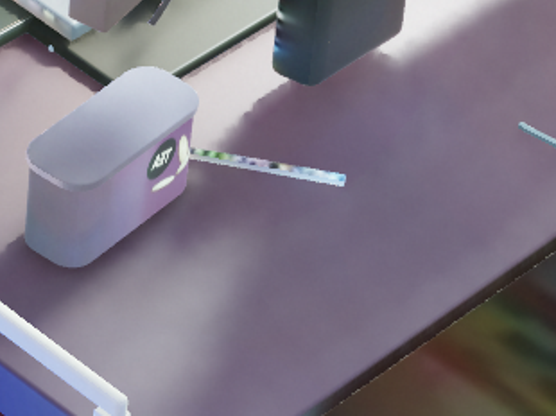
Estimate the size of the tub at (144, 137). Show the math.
True size ≈ 16.4 cm
Edge pixels: (25, 228), (198, 98)
Apparent size = √((198 - 25)² + (228 - 98)²) = 216 px
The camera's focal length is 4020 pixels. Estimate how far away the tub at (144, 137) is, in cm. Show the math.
Depth = focal length × true size / apparent size = 4020 × 16.4 / 216 = 305.2 cm
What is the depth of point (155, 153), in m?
3.037
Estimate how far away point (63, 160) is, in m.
2.988
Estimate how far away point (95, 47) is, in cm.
320.9
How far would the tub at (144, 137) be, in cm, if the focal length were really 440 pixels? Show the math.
Depth = focal length × true size / apparent size = 440 × 16.4 / 216 = 33.4 cm
